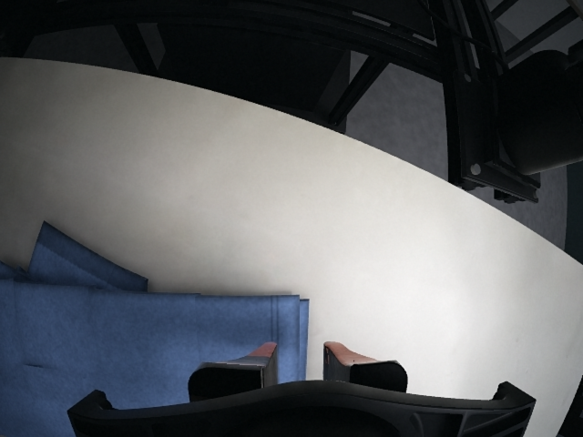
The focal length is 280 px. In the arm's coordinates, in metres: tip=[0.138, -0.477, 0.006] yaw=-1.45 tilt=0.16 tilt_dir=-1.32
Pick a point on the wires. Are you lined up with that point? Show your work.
Wires: pixel (430, 14)
Spot straight below the gripper: (293, 344)
Error right in the picture: about 0.159 m
Error up in the picture: about 0.322 m
Picture right, in the arm's axes = (cos(yaw), sin(yaw)) = (cos(-1.45), sin(-1.45)) = (0.121, -0.993)
Picture up, in the arm's axes = (-sin(yaw), cos(yaw)) = (0.993, 0.121)
Move = error right * picture right + error up * picture up = 0.159 * (0.121, -0.993) + 0.322 * (0.993, 0.121) = (0.339, -0.119) m
Target = tip + move = (0.138, -0.477) + (0.339, -0.119) = (0.477, -0.596) m
Distance to move = sqrt(0.339^2 + (-0.119)^2) = 0.359 m
Lined up (within 0.02 m)? 0.359 >= 0.02, so no
